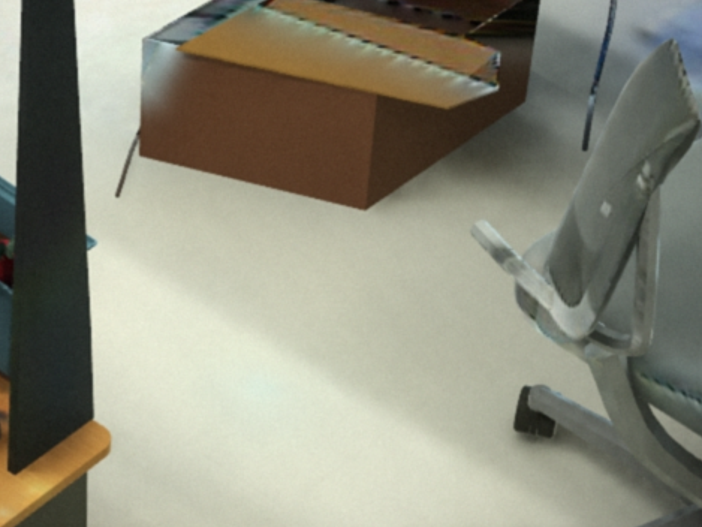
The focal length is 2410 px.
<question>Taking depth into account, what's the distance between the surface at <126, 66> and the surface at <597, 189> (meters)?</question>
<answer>Approximately 1.41 m.</answer>
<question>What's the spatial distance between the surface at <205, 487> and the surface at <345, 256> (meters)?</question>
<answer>About 0.50 m.</answer>
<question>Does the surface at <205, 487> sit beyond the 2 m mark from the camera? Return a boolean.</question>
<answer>True</answer>
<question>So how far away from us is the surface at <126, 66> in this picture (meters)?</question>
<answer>Maybe 3.63 m.</answer>
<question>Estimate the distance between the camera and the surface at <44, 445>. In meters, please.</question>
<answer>Looks like 2.10 m.</answer>
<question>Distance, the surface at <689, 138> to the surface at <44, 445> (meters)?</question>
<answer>About 0.64 m, straight-line.</answer>
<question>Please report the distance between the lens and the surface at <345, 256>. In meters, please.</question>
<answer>3.30 m.</answer>
